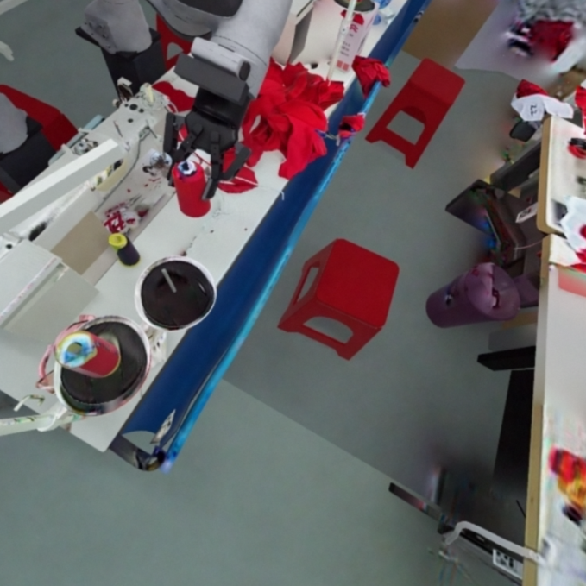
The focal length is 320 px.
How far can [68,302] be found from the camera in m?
0.64

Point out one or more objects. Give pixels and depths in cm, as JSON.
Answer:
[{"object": "red cloth", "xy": [368, 65], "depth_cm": 108.8}, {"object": "red thread cone", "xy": [185, 171], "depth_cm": 43.8}, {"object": "red fabric", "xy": [307, 138], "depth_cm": 91.7}]

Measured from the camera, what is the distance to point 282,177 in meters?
0.92

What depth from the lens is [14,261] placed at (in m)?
0.53

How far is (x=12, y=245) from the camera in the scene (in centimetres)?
53.9

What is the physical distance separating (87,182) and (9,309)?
0.26m

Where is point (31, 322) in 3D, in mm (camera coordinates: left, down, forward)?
(472, 41, 577)

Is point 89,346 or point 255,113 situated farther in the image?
point 255,113

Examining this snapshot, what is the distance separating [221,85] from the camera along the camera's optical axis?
1.191ft

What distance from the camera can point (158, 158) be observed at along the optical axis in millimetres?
854

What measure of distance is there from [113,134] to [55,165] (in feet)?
0.41

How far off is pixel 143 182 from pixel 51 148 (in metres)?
0.33

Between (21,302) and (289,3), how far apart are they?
62.8 centimetres

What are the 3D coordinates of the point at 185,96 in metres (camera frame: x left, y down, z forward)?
(0.351, -0.643, 0.925)

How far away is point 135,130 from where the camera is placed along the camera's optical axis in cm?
63.6

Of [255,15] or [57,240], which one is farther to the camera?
[57,240]

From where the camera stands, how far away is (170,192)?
33.08 inches

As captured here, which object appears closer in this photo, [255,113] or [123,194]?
[123,194]
